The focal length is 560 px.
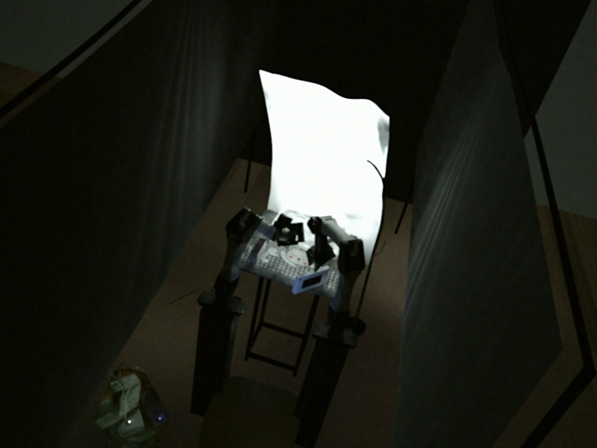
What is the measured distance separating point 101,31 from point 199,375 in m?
1.655

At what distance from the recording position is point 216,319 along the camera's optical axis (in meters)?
2.349

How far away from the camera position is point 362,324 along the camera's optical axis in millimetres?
3449

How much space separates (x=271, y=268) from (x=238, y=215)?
1.606 feet

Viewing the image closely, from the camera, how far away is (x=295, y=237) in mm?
2545

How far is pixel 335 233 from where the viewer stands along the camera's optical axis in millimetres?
2196

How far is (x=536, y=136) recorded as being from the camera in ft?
5.025

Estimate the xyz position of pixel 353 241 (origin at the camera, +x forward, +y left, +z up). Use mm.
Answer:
(2148, -210, -68)

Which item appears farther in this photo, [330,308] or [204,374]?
[204,374]

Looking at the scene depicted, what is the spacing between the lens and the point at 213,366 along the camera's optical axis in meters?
2.535

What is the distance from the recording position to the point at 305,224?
289.7 centimetres

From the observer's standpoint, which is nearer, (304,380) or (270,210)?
(304,380)

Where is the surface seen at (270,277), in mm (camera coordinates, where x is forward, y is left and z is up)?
(2558, 130, -247)

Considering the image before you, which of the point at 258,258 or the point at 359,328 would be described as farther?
the point at 359,328

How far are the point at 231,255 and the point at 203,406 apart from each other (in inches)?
37.21

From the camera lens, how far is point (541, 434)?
3.406ft

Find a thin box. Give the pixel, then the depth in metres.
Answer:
(306, 279), 2.484 metres

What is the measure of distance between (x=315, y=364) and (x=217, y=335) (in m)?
0.439
